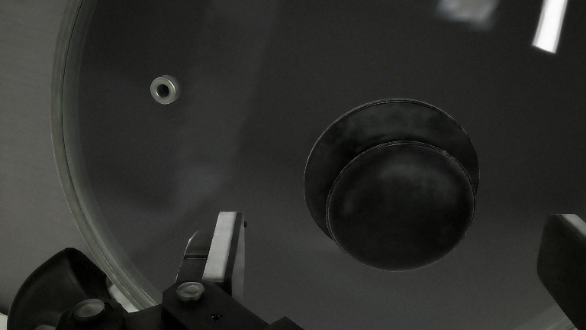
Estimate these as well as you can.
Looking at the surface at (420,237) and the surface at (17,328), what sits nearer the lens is the surface at (420,237).
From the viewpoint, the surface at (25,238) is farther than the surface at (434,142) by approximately 17cm.
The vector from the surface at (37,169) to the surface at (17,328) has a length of 12cm.
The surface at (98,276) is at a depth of 25cm.
